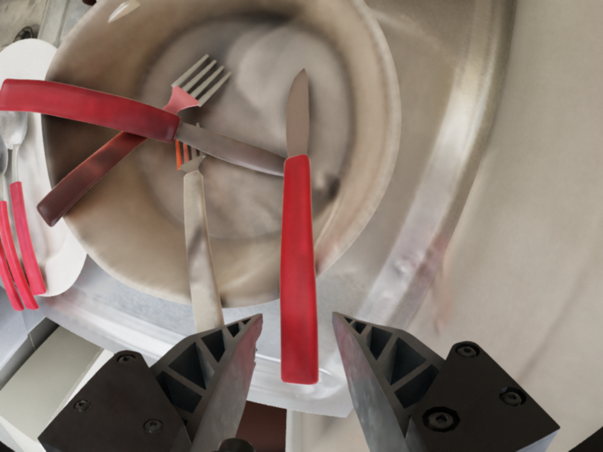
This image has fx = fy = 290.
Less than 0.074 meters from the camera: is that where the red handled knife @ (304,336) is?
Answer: No.
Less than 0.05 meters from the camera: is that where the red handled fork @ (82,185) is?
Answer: No.
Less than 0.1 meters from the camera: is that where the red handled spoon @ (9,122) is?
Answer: No.
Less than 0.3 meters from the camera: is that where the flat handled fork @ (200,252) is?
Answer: Yes.
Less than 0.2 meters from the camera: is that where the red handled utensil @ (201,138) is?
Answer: Yes.
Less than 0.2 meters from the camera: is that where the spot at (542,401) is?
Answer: Yes.
